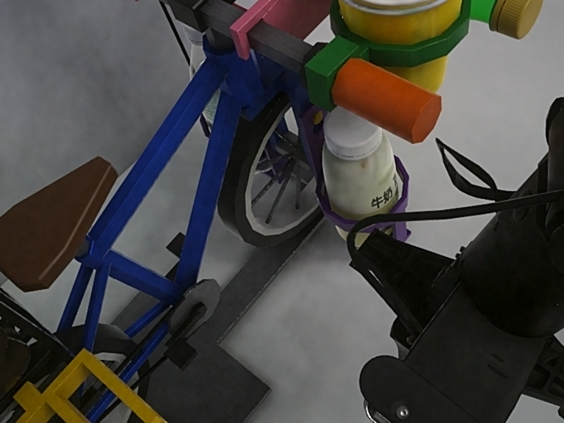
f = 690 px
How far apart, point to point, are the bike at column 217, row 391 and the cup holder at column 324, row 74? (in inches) 13.5
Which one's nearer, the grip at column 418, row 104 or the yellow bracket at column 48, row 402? grip
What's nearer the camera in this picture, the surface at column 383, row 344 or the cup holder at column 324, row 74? cup holder at column 324, row 74
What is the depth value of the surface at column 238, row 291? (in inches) 24.7
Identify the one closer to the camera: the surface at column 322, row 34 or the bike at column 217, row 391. bike at column 217, row 391
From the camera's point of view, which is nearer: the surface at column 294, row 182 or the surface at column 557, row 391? surface at column 557, row 391
